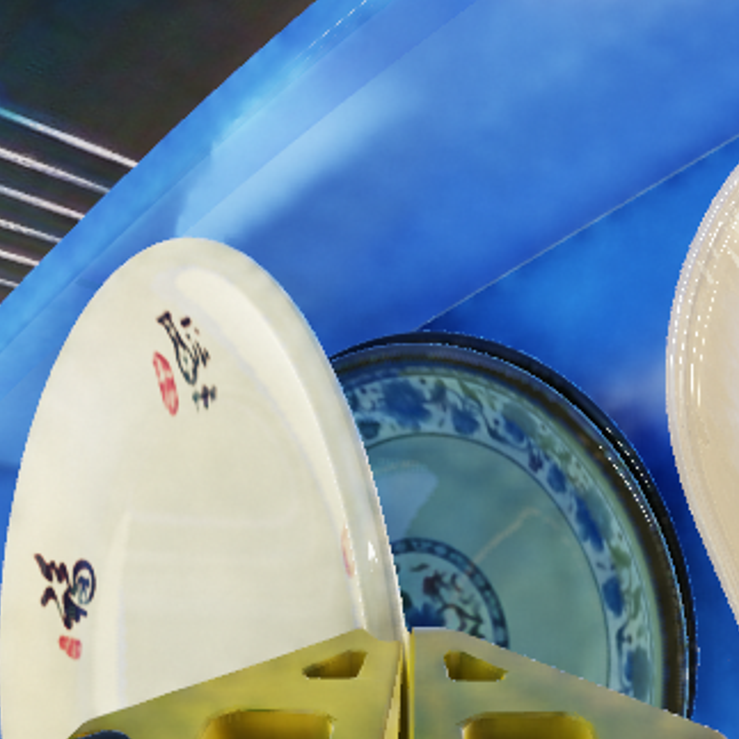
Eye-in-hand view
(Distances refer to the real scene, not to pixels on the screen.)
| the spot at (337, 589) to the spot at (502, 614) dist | 0.090 metres |
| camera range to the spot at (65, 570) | 0.192 metres |
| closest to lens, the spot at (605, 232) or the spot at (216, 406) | the spot at (216, 406) |
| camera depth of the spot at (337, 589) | 0.116 metres |
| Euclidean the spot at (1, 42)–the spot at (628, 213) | 0.208 metres |
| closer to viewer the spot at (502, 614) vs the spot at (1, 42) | the spot at (502, 614) |
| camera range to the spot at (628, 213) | 0.203 metres |
